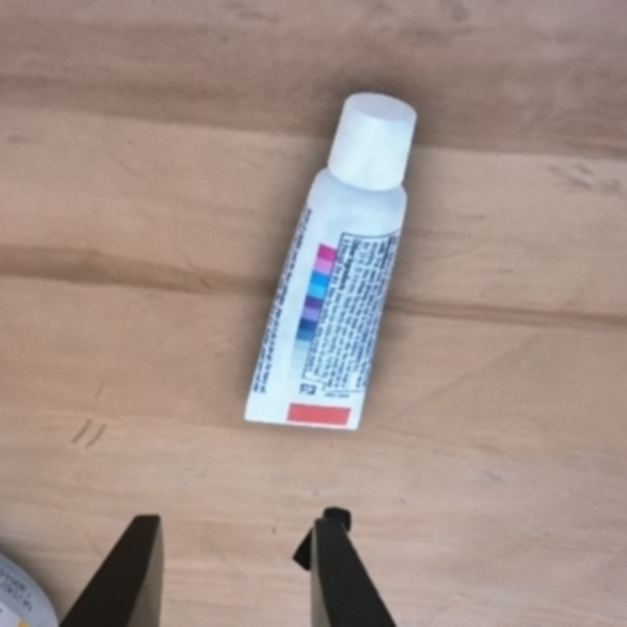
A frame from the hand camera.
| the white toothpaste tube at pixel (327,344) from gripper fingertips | 7.2cm |
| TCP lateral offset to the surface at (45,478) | left 7.2cm |
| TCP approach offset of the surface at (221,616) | 8.0cm |
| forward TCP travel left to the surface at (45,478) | 8.5cm |
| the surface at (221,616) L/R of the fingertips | left |
